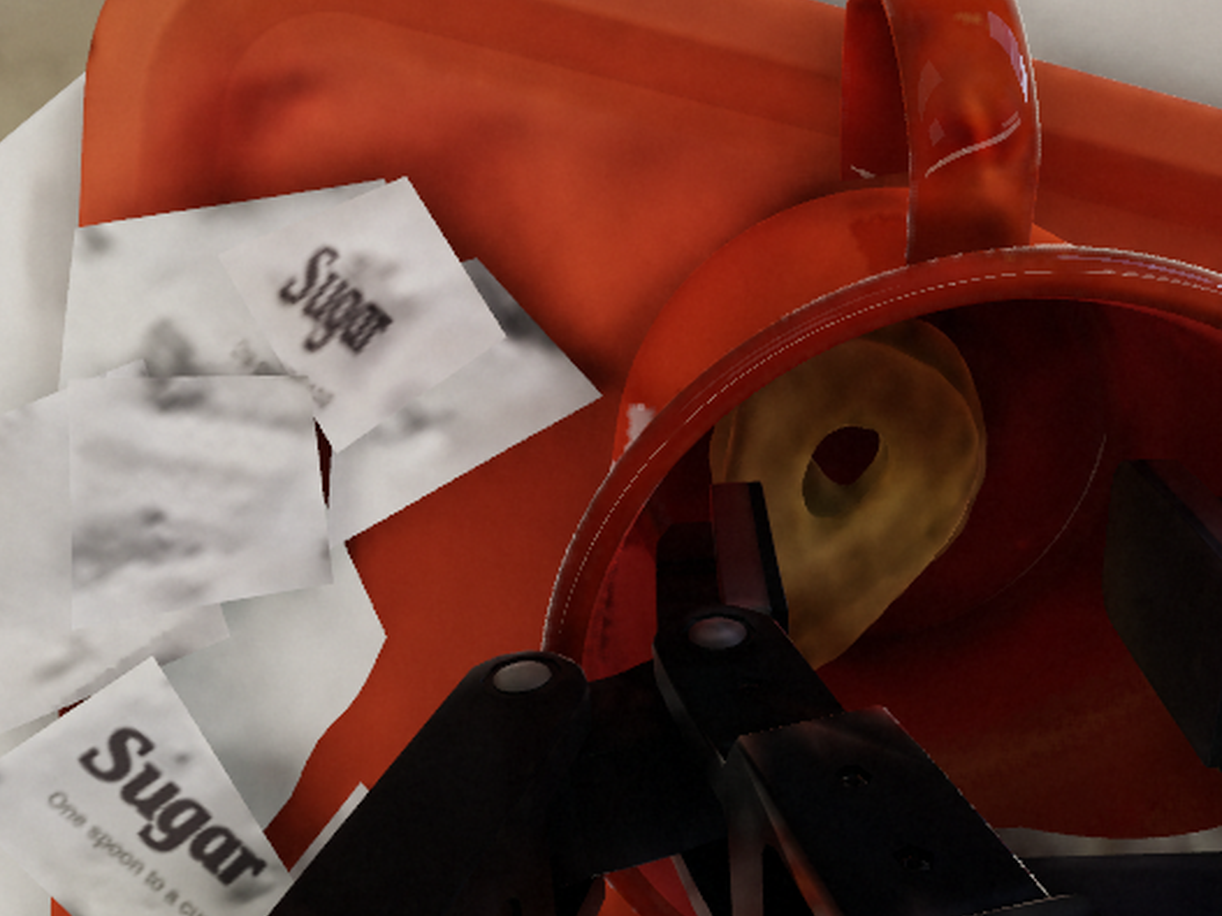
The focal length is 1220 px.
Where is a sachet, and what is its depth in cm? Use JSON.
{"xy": [223, 527], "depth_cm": 18.3}
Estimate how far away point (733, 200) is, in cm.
17.9
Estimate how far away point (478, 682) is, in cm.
10.8
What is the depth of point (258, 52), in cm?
16.9
